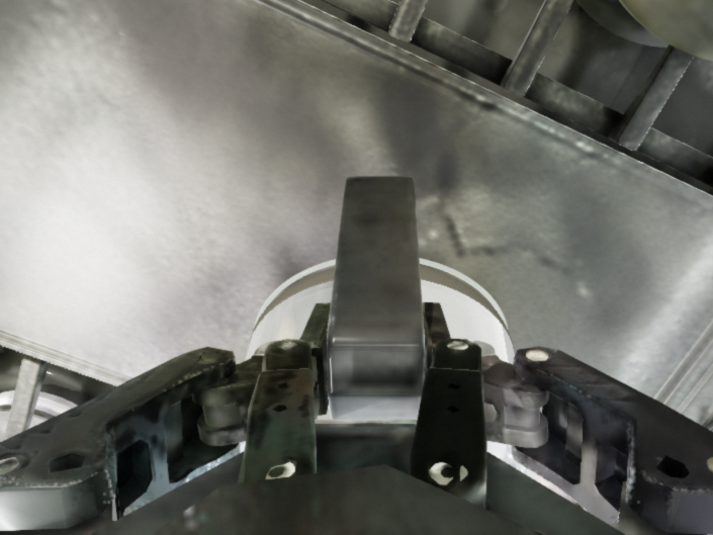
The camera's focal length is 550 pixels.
sideways move needed to align with the stove grate at column 502, row 70? Right: 0.058 m.
Along the gripper's pointing direction, how far is the fingertip plane from the stove grate at column 502, row 70? 0.101 m.
in the cam frame, jaws up or down toward the stove grate at column 502, row 70 Up.
